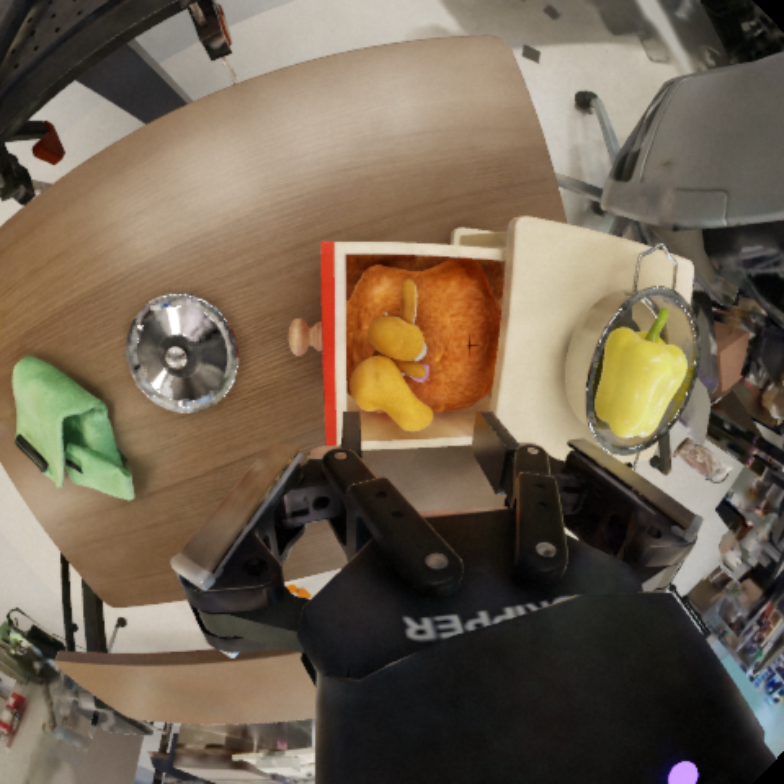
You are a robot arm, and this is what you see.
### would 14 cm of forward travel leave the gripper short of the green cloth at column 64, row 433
No.

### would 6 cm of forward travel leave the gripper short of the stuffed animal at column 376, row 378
No.

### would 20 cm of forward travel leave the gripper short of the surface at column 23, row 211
No.

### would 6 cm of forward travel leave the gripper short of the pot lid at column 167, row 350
Yes.

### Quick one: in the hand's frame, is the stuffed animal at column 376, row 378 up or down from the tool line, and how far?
1.2 cm up.

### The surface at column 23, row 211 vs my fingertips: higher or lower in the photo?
Higher.

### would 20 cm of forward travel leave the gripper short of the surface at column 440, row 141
No.

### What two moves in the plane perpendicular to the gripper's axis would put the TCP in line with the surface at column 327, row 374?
4.2 cm left, then 1.5 cm up.

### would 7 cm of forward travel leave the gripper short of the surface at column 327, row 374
No.

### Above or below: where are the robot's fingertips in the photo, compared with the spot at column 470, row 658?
Above.

